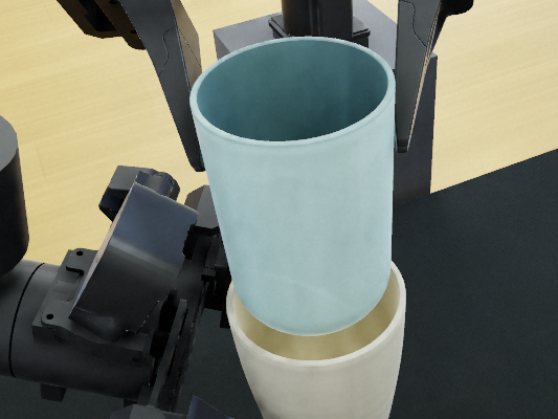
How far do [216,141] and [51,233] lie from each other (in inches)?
62.62

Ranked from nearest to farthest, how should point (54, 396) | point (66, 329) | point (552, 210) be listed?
1. point (66, 329)
2. point (54, 396)
3. point (552, 210)

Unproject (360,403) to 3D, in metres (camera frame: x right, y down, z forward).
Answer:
(0.035, 0.083, 0.321)

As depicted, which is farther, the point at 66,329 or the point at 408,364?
the point at 408,364

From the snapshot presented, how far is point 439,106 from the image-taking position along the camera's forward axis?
2.004 meters

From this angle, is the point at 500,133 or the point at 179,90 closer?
the point at 179,90

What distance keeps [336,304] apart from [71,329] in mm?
122

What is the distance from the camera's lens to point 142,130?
6.707ft

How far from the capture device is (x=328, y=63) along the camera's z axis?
28.6cm

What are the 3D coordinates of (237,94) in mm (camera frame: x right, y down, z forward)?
(-16, -44, 289)

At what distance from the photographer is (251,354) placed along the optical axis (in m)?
0.309

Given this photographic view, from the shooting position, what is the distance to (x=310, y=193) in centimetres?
24.5

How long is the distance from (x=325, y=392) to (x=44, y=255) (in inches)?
58.62

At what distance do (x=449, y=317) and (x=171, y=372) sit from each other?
0.857ft

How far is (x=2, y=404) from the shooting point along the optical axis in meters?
0.522

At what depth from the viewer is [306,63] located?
0.949ft

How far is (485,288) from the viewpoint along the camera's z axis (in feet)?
1.846
